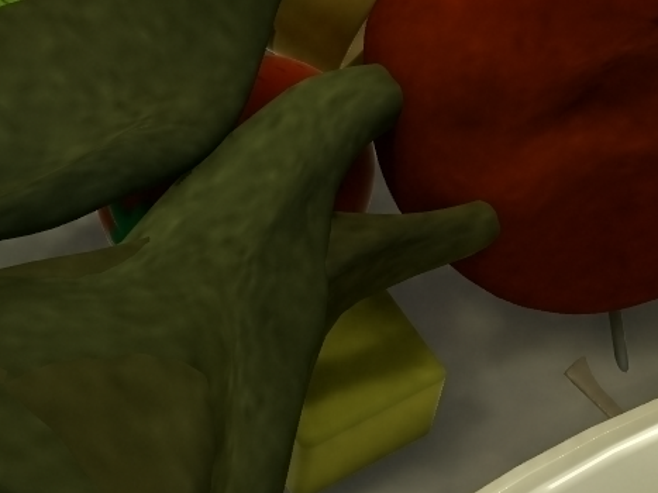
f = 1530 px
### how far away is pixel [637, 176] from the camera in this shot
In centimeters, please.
Around 23.3 centimeters

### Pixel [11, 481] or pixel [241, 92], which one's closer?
Pixel [11, 481]

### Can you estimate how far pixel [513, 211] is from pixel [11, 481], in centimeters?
Around 8.9 centimeters

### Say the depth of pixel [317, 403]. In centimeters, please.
Around 24.7 centimeters

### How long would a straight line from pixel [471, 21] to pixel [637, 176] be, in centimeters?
Around 3.5 centimeters

